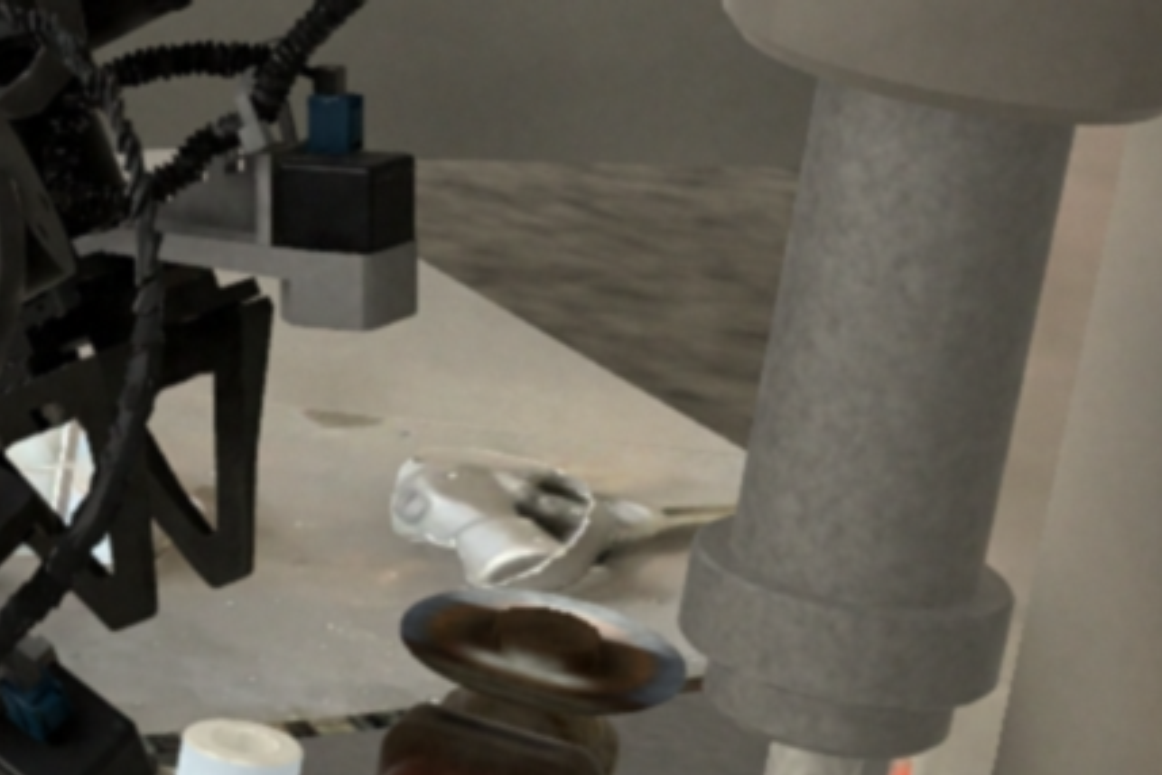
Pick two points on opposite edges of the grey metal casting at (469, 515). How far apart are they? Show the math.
True size ≈ 8.1 cm
Endpoints: (393, 499), (576, 539)
Size in pixels = sqrt((576 - 393)^2 + (539 - 499)^2) = 187 px
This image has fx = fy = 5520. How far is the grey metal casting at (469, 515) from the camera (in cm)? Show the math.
Depth = focal length * true size / size in pixels = 5520 * 8.1 / 187 = 239.1 cm
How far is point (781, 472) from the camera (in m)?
1.025
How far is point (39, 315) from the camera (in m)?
1.512
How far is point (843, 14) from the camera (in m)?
0.975
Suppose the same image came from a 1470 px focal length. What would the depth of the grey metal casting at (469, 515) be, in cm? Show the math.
Depth = focal length * true size / size in pixels = 1470 * 8.1 / 187 = 63.7 cm
